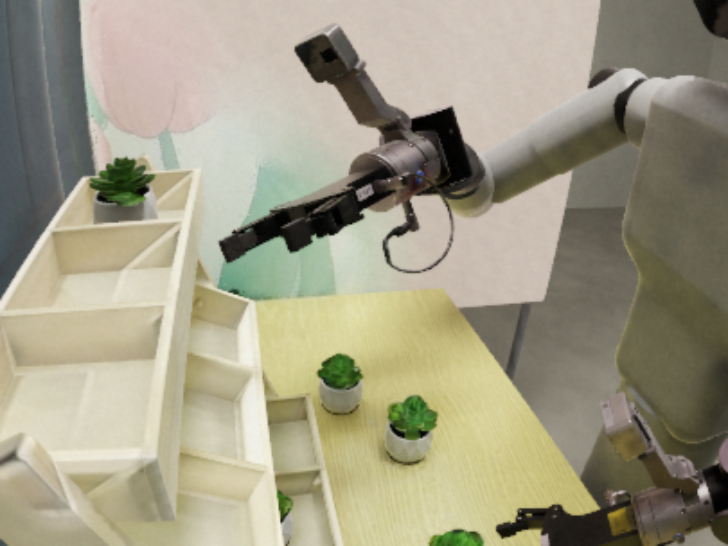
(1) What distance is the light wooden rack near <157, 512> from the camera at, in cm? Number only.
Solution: 24.9
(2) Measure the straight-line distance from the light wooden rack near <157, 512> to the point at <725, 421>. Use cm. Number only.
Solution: 58.6
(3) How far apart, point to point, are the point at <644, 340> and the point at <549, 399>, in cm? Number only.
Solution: 141.0
